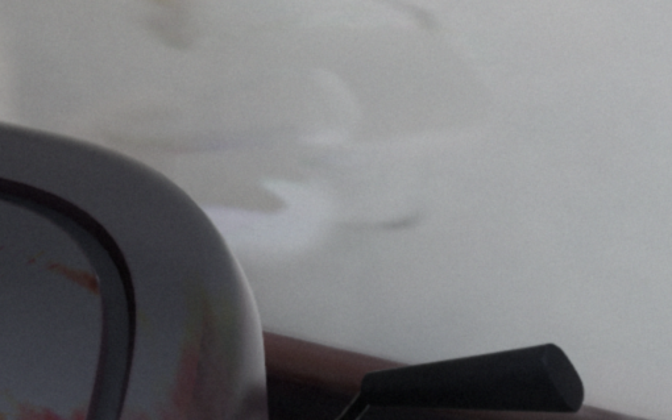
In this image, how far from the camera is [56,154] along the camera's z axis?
1.522 m

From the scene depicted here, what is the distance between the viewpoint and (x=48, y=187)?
1.511 m

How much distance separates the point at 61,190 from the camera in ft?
4.957

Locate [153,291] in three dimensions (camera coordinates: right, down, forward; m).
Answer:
(-0.057, 0.026, 1.486)

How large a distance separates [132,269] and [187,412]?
0.193 ft

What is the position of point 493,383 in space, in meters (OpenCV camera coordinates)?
(0.052, 0.057, 1.554)

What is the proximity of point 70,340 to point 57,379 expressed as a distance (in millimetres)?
16

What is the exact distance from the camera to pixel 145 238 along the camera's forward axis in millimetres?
1500

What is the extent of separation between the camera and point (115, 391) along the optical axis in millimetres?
1464

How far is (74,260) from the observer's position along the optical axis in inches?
58.61

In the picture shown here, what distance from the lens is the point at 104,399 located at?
146.2cm

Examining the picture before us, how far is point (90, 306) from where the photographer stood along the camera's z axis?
1477 mm

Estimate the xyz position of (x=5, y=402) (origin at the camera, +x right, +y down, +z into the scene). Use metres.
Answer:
(-0.101, 0.059, 1.449)

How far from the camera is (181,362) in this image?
4.818 ft
